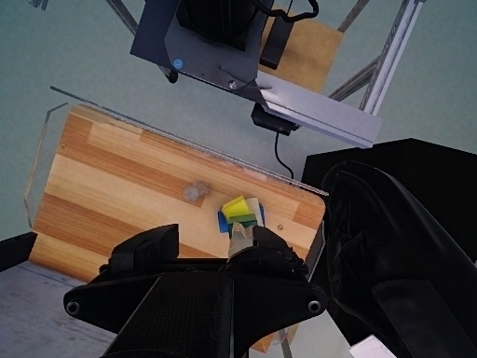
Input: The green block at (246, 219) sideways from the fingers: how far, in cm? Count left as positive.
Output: -2.4
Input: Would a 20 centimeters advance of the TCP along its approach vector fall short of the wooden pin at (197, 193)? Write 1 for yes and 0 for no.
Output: 0
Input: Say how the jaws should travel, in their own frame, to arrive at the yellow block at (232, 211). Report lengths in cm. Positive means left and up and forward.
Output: [-0.9, 0.1, 8.1]
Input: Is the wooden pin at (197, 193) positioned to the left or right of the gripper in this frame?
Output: left
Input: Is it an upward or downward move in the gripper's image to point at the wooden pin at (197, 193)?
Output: up
